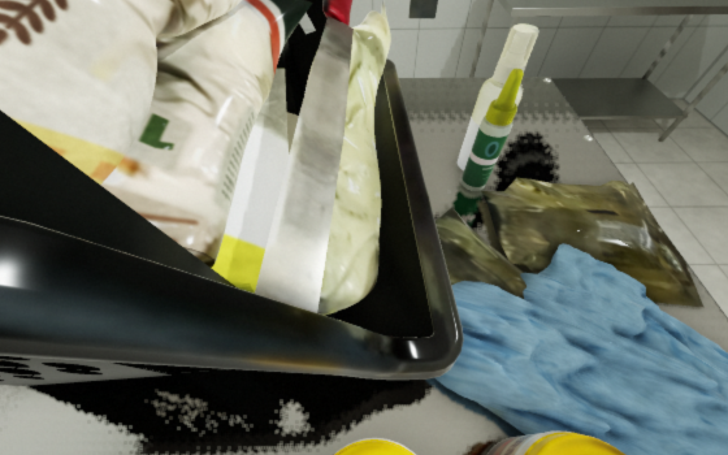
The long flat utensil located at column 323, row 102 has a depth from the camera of 18.7 centimetres.
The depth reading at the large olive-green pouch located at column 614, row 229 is 23.2 centimetres.
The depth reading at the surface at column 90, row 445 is 16.8 centimetres.
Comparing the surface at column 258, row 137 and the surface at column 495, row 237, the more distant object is the surface at column 495, row 237.
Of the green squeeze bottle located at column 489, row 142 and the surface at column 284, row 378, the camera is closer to the surface at column 284, row 378.
